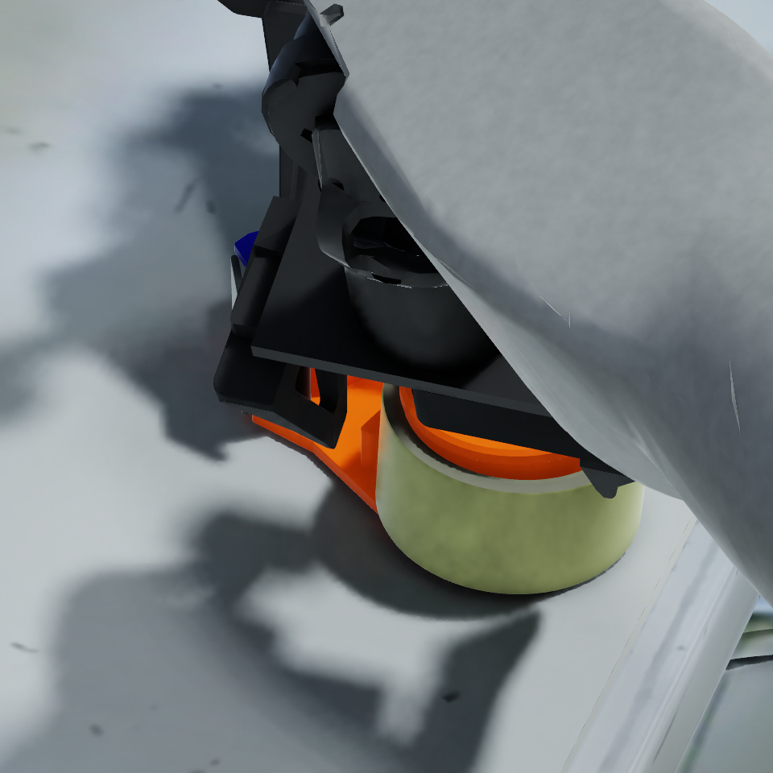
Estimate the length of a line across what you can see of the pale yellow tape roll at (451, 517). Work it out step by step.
Physical size: about 8.4 cm
Edge pixels: (377, 464), (615, 560)
Apparent size = sqrt((615 - 377)^2 + (560 - 464)^2) = 257 px
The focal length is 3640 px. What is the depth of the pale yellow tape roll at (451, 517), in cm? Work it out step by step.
Distance from the camera = focal length * physical size / apparent size = 3640 * 8.4 / 257 = 119.0 cm
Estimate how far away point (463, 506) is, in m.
1.167
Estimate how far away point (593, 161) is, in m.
0.858
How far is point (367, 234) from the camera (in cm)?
101.5
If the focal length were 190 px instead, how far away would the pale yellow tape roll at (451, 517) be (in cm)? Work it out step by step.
Distance from the camera = focal length * physical size / apparent size = 190 * 8.4 / 257 = 6.2 cm
